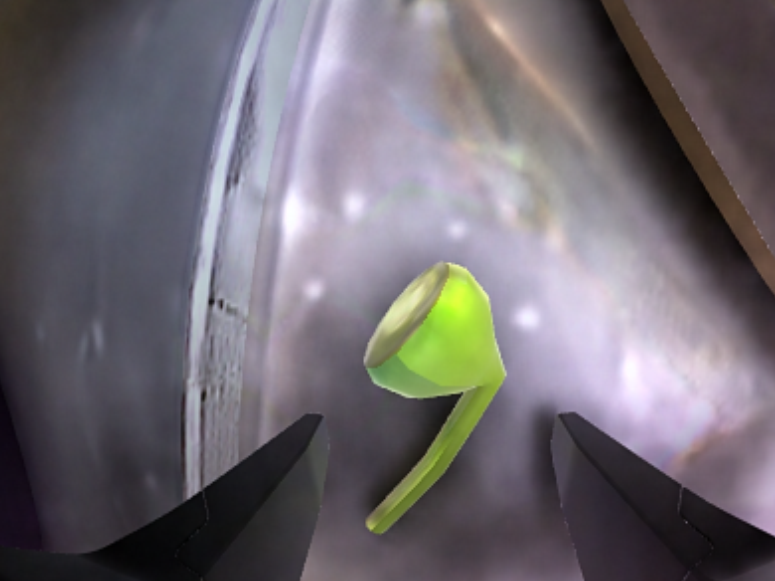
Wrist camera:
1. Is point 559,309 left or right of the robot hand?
Going by the photo, right.
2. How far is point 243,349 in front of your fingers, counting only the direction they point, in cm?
Around 3.0 centimetres forward.
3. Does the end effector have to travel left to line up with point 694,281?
No
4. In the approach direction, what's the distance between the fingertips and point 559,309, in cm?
Around 2.1 centimetres to go.
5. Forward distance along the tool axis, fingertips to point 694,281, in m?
I'd say 0.017 metres.
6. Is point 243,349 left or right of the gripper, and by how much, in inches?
Estimate: 2.2 inches to the left.
